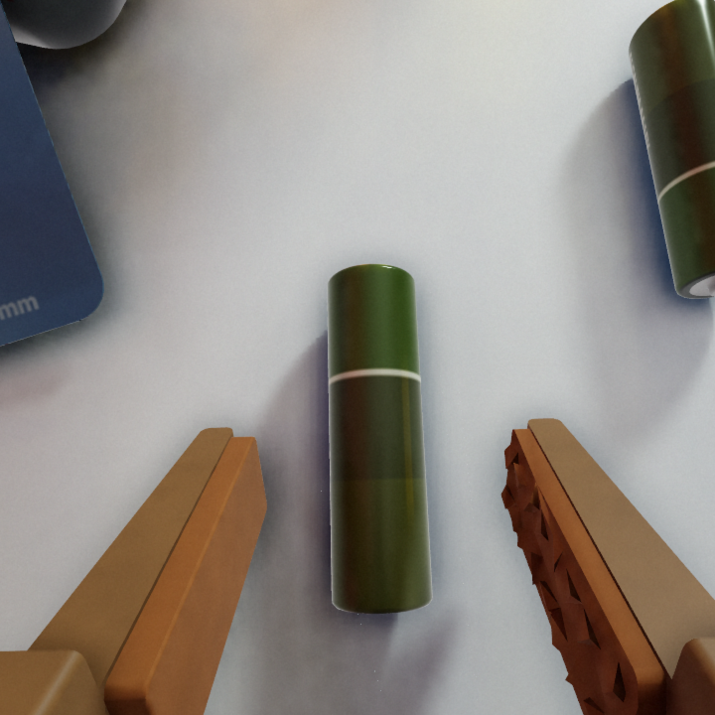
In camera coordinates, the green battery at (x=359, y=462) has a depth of 7 cm.
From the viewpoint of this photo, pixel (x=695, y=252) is 8 cm away.
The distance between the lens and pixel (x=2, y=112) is 8 cm.
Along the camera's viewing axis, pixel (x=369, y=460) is 7 cm out.
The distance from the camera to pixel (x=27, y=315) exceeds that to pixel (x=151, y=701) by 5 cm.
